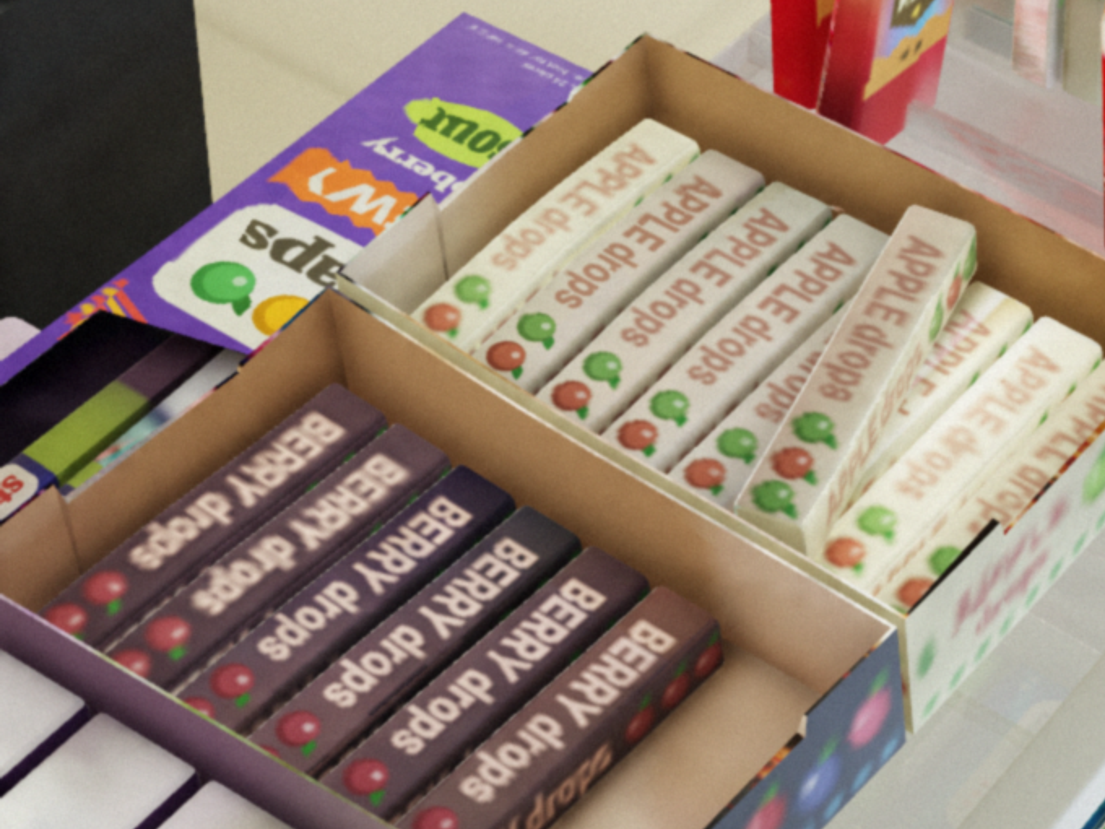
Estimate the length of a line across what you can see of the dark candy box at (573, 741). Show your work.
True size ≈ 2.1 cm
Opposite edges: (533, 698), (605, 775)
Apparent size = sqrt((605 - 533)^2 + (775 - 698)^2) = 105 px
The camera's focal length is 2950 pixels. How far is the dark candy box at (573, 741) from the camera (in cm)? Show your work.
Distance from the camera = focal length * true size / apparent size = 2950 * 2.1 / 105 = 59.0 cm
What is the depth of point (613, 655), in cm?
58.6
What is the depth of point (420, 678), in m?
0.58
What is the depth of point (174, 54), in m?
1.30
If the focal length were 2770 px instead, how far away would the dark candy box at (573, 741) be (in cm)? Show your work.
Distance from the camera = focal length * true size / apparent size = 2770 * 2.1 / 105 = 55.4 cm
